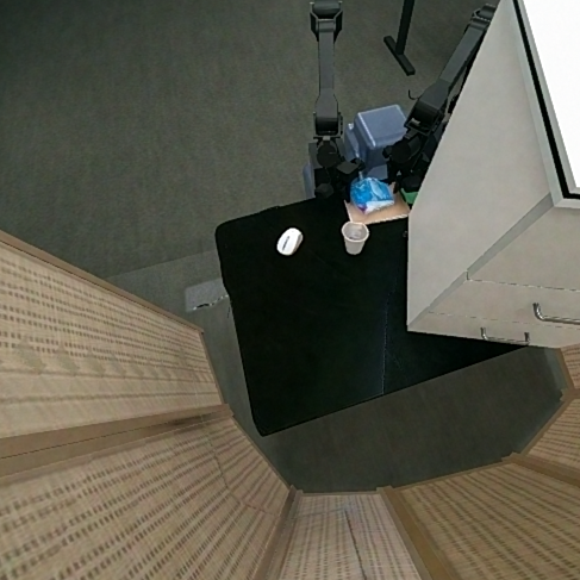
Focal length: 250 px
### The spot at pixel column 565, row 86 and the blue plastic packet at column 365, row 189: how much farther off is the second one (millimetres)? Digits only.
617

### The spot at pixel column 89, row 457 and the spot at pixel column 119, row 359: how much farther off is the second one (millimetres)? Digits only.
254

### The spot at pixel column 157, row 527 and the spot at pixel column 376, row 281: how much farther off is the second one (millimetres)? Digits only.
208

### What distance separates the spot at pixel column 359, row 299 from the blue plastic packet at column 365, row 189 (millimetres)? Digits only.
376

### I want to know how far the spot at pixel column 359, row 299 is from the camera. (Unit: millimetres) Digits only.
748

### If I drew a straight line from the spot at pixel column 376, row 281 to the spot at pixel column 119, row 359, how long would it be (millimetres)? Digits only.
806

